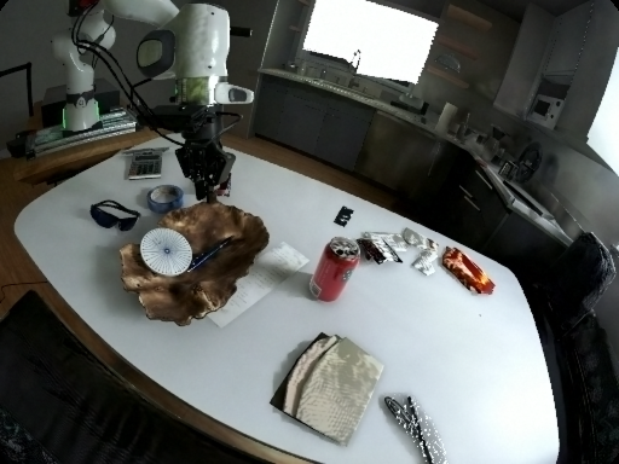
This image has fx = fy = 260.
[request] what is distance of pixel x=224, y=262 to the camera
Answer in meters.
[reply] 0.482 meters.
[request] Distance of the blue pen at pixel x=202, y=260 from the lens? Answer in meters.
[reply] 0.465 meters.
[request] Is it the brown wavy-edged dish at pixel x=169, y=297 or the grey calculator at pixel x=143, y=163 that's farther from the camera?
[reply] The grey calculator.
